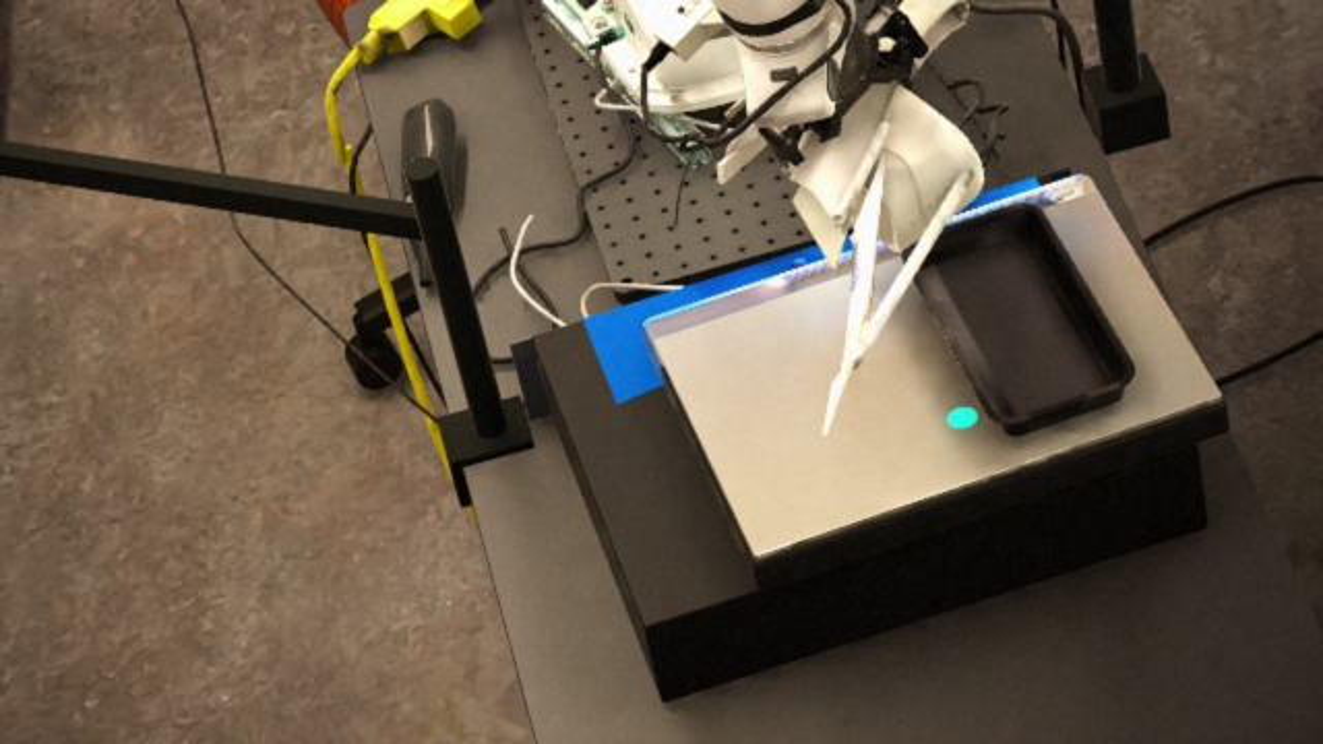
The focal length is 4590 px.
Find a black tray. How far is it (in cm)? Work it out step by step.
Pixel: (1040, 354)
Endpoints: (955, 356), (1087, 284)
Apparent span = sqrt((1087 - 955)^2 + (356 - 284)^2) = 150 px
Real span ≈ 12.3 cm
Depth = focal length * real span / apparent span = 4590 * 12.3 / 150 = 376.4 cm
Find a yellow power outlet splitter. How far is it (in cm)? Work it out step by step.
Pixel: (416, 17)
Endpoints: (366, 35), (475, 5)
Apparent span = sqrt((475 - 366)^2 + (35 - 5)^2) = 113 px
Real span ≈ 10.4 cm
Depth = focal length * real span / apparent span = 4590 * 10.4 / 113 = 422.4 cm
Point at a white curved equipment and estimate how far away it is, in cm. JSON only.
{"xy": [916, 187], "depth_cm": 346.8}
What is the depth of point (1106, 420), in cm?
349.6
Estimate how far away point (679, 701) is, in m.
3.536
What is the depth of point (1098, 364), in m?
3.538
